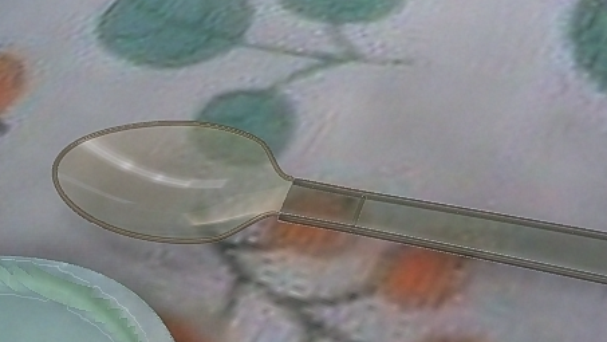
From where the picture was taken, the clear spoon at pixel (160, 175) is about 21.5 centimeters away.
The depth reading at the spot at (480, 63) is 22.6 centimeters.
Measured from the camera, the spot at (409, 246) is 19.7 centimeters away.
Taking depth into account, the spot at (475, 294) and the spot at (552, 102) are 4.7 centimeters apart.
